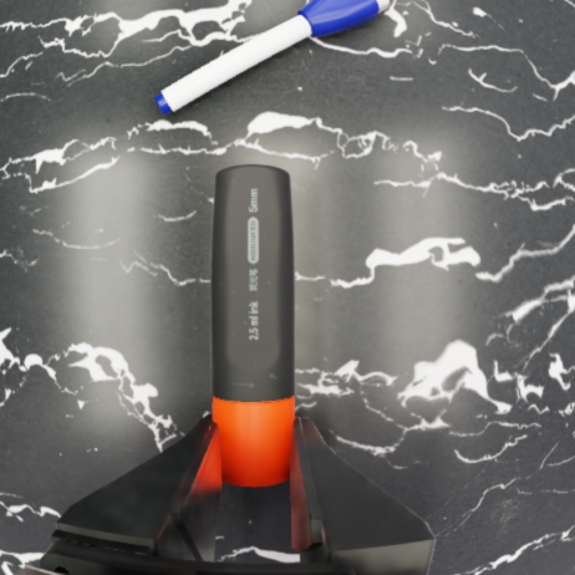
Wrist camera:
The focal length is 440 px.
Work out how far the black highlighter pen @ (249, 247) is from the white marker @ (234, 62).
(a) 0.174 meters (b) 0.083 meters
b
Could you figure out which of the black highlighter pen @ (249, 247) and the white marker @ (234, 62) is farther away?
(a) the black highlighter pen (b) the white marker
b
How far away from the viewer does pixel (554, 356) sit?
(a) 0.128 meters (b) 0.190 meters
b
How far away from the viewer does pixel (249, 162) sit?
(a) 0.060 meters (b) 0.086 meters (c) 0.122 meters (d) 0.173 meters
d
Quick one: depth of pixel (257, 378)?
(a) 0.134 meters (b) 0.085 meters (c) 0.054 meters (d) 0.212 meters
a
